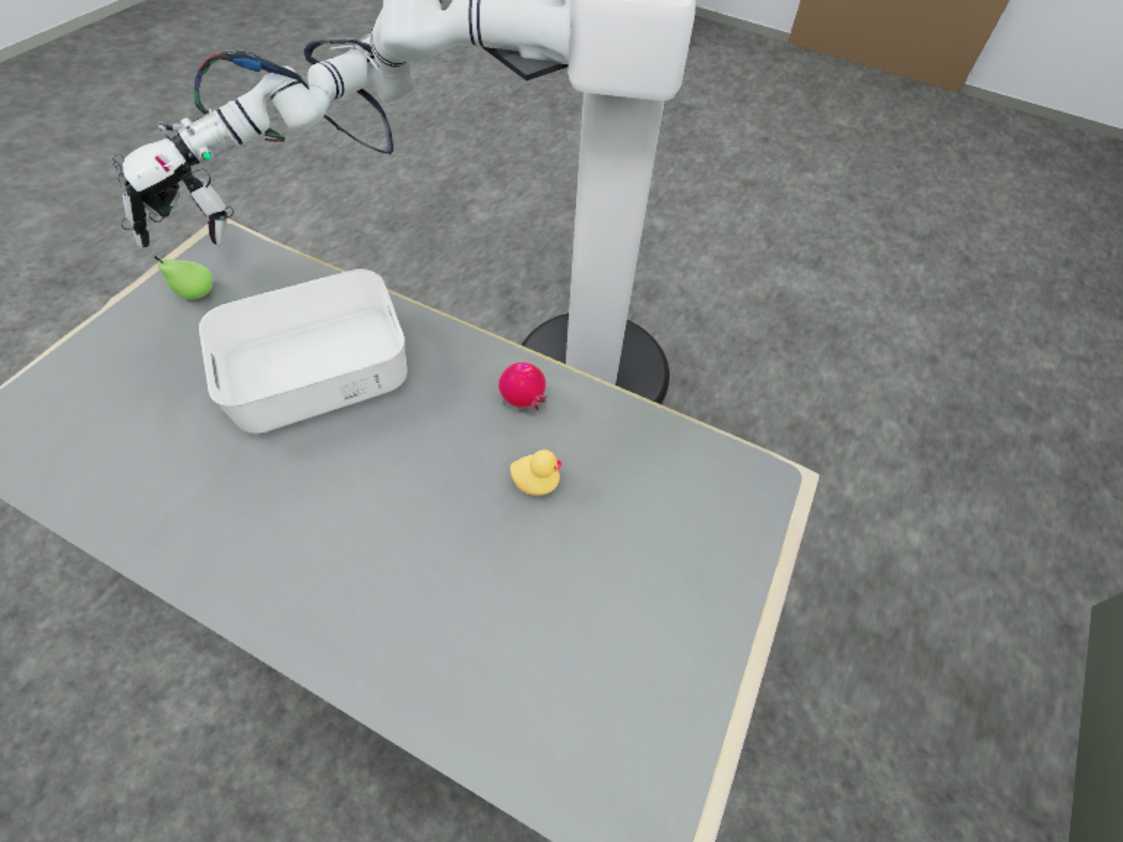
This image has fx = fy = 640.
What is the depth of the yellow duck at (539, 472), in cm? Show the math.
True size ≈ 7.4 cm
Edges: (514, 483), (561, 464)
Apparent size = √((561 − 514)² + (483 − 464)²) = 51 px
Distance from the camera = focal length × true size ÷ apparent size = 640 × 7.4 ÷ 51 = 92.9 cm
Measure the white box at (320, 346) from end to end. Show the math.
True size ≈ 30.1 cm
Edges: (206, 379), (398, 324)
Apparent size = √((398 − 206)² + (379 − 324)²) = 200 px
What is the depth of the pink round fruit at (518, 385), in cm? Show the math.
True size ≈ 7.4 cm
Edges: (498, 385), (546, 385)
Apparent size = 546 − 498 = 48 px
Distance from the camera = focal length × true size ÷ apparent size = 640 × 7.4 ÷ 48 = 98.7 cm
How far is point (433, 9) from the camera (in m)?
0.915
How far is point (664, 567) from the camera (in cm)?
88.7
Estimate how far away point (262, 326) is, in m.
1.071
